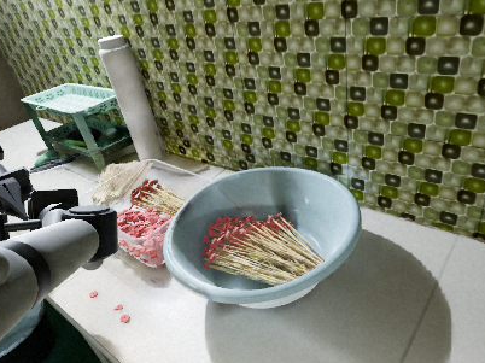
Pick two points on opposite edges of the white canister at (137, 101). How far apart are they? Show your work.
True size ≈ 7.6 cm
Edges: (120, 107), (147, 98)
Size in the image = sqrt((147 - 120)^2 + (107 - 98)^2) = 28 px
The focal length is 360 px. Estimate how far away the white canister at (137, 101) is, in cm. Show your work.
Depth = focal length * true size / size in the image = 360 * 7.6 / 28 = 97.7 cm
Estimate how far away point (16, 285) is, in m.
0.26
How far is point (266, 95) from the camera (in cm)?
77.5
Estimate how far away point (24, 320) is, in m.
1.52
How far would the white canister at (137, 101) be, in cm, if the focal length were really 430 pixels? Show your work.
Depth = focal length * true size / size in the image = 430 * 7.6 / 28 = 116.7 cm
